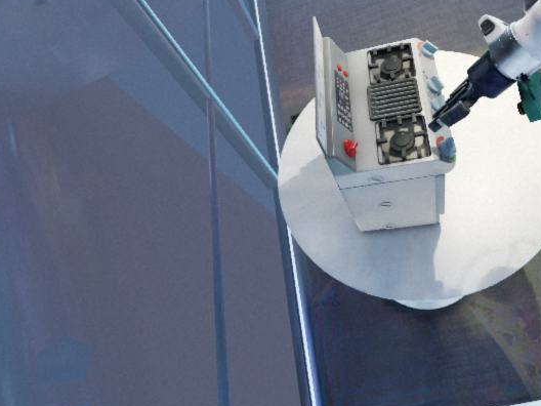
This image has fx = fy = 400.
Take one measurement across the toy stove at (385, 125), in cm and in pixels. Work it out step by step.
Actual size ≈ 50.7 cm
Edges: (383, 45), (388, 228)
Size in pixels = √((388 - 383)² + (228 - 45)²) = 183 px
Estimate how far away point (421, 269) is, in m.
1.130
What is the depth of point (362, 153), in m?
0.922
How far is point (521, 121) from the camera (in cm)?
124.7
